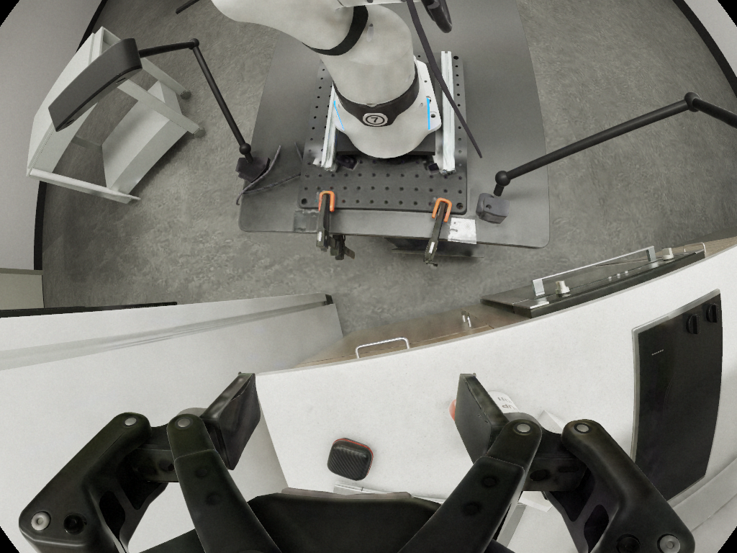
Input: 70 cm — is the small black case seen at (350, 466) closer than that to the camera? Answer yes or no.
Output: yes
Input: 300 cm — is the trolley seen at (164, 120) closer than that to the camera? Answer yes or no.
Output: yes
Input: 200 cm — is the cabinet door seen at (433, 330) closer than that to the camera? Answer yes or no.
Output: yes
Input: 30 cm — is the spot at pixel (435, 429) closer than that to the camera? Answer yes or no.
Output: no
Input: 300 cm — is the spot at pixel (306, 271) closer than that to the camera? Answer yes or no.
Output: yes
Input: 80 cm — is the spot at pixel (540, 65) closer than that to the camera? Answer yes or no.
Output: no
